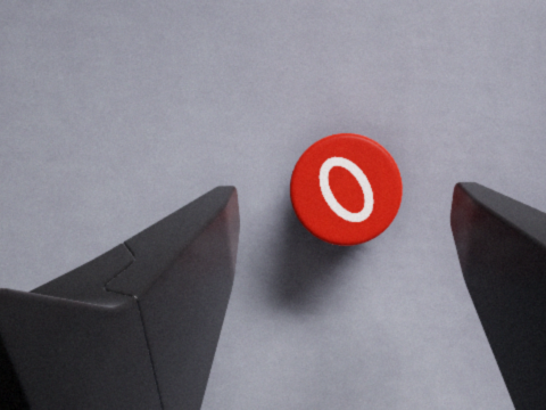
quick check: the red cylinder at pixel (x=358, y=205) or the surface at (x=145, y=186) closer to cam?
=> The red cylinder at pixel (x=358, y=205).
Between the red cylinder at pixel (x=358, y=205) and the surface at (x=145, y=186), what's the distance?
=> 70 mm.
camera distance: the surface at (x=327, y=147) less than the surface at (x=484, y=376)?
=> Yes.
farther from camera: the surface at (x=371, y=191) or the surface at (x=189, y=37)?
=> The surface at (x=189, y=37).
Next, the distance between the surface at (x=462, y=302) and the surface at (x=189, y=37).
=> 116 mm.
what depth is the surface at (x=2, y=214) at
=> 163 mm.
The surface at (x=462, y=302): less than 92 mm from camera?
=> No.
